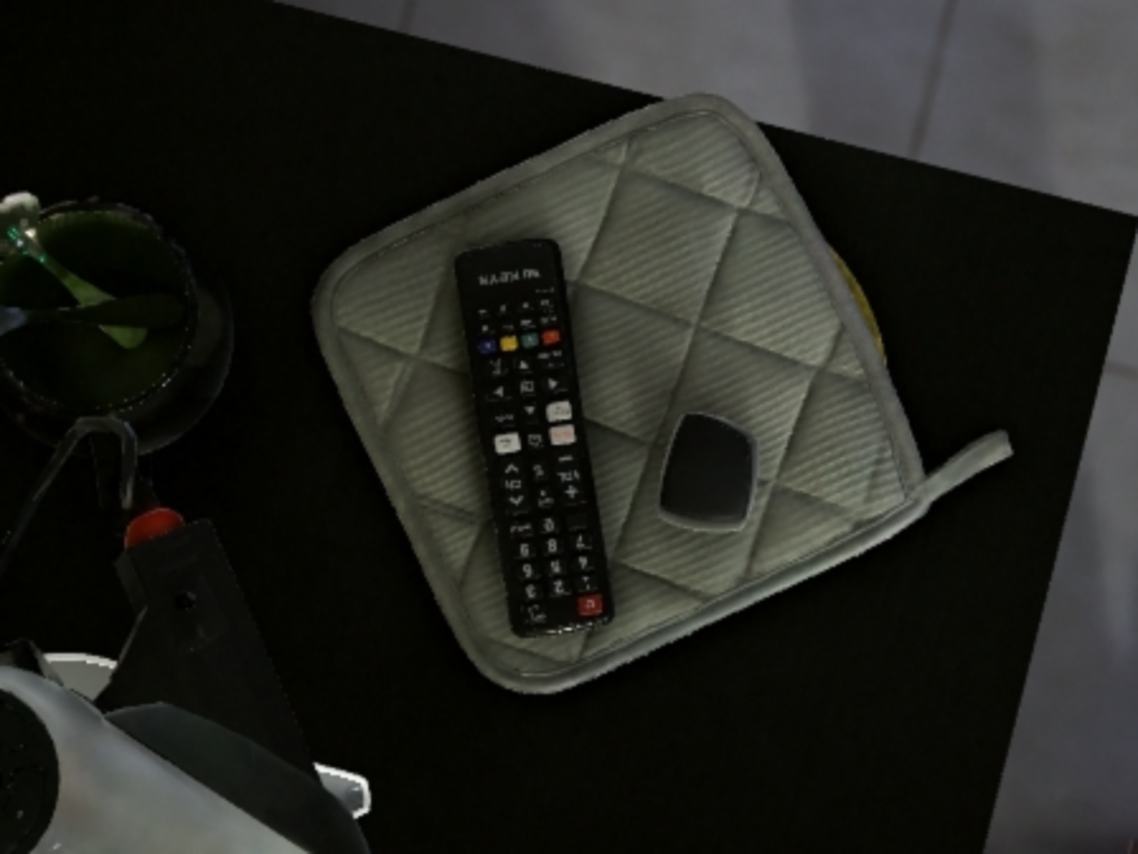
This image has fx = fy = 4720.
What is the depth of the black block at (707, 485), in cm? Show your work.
True span: about 4.8 cm
Endpoints: (696, 531), (724, 419)
Span in the image = sqrt((724 - 696)^2 + (531 - 419)^2) = 115 px
Distance = focal length * true span / span in the image = 4720 * 4.8 / 115 = 197.0 cm
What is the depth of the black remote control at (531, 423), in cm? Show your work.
True span: about 16.7 cm
Endpoints: (504, 242), (563, 635)
Span in the image = sqrt((563 - 504)^2 + (635 - 242)^2) = 397 px
Distance = focal length * true span / span in the image = 4720 * 16.7 / 397 = 198.5 cm
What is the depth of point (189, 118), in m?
2.019
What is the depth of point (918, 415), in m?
2.007
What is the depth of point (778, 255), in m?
1.993
